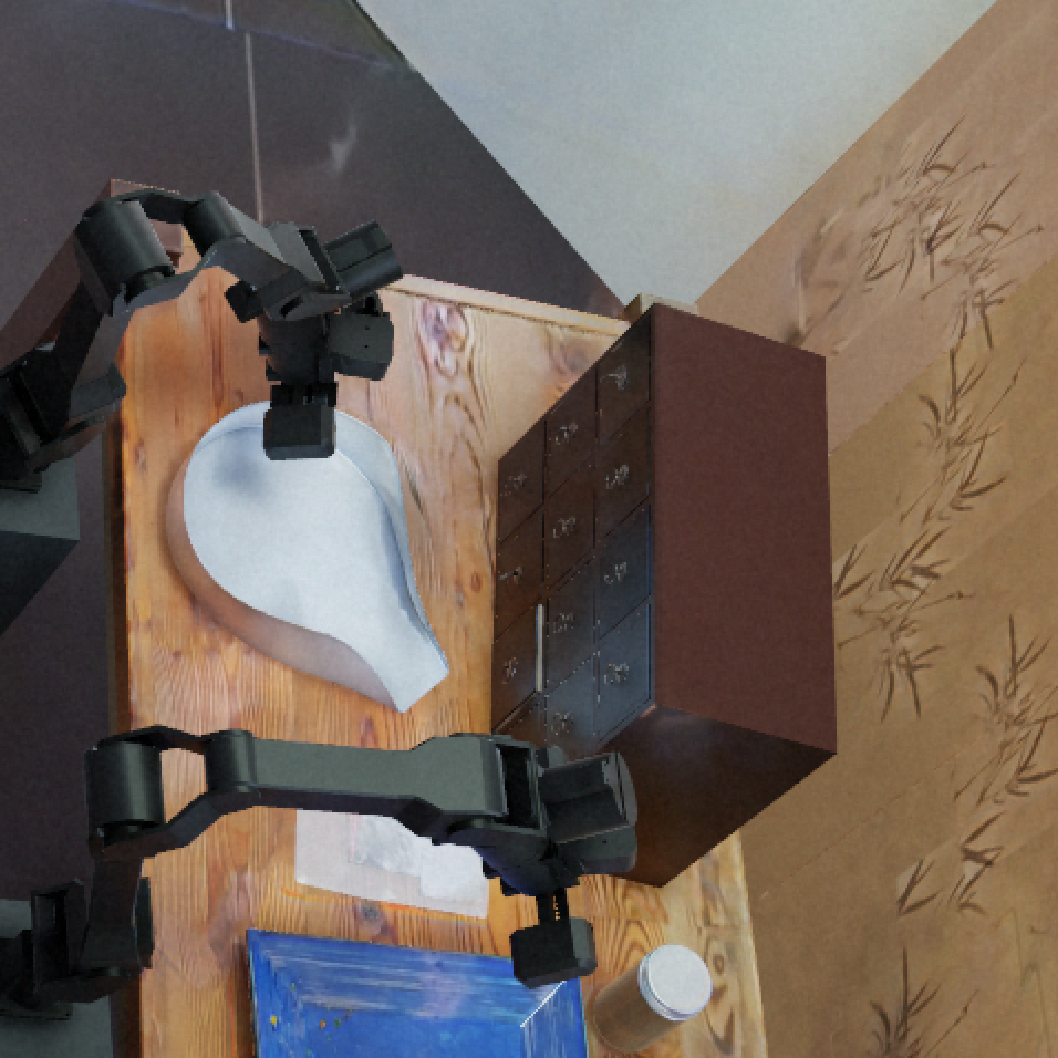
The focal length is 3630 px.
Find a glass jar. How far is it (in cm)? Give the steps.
Position in the image: (618, 1019)
Opposite edges: (610, 983), (652, 1043)
Apparent span = √((652 - 610)² + (1043 - 983)²) = 73 px
Real span ≈ 6.3 cm
Depth = focal length × real span / apparent span = 3630 × 6.3 / 73 = 313.3 cm
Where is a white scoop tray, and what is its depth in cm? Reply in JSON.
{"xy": [350, 600], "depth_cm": 324.0}
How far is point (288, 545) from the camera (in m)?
3.24
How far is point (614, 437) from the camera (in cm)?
317.6
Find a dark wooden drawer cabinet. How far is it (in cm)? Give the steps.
Position in the image: (704, 709)
Opposite edges: (662, 303), (662, 887)
Apparent span = 887 - 303 = 584 px
Real span ≈ 51.8 cm
Depth = focal length × real span / apparent span = 3630 × 51.8 / 584 = 322.0 cm
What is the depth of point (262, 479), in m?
3.26
